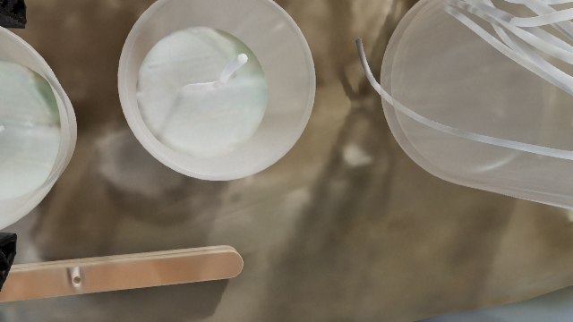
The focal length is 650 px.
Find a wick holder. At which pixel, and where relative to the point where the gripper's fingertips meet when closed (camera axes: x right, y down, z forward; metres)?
(143, 268), offset (0.034, 0.048, 0.053)

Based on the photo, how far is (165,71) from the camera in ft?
0.756

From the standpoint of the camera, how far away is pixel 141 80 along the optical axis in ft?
0.749

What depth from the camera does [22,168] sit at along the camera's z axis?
0.214 m

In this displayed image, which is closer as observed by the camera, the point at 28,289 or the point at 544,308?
the point at 28,289

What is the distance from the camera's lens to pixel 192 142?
0.765 feet

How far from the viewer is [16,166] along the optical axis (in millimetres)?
214

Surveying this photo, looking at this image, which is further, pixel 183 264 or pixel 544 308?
pixel 544 308

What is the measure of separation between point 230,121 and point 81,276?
0.077 m

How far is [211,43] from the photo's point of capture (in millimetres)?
233

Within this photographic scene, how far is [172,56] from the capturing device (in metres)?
0.231

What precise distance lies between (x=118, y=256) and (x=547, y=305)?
0.581ft

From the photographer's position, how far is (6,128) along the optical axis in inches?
8.38

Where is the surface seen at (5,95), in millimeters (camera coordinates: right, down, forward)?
(-91, -21, 212)

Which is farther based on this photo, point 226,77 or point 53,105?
point 53,105

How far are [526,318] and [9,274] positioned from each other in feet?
0.644

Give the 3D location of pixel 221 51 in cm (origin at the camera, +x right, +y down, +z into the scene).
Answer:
(-2.3, -3.9, 23.4)

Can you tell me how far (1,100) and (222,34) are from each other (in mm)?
78
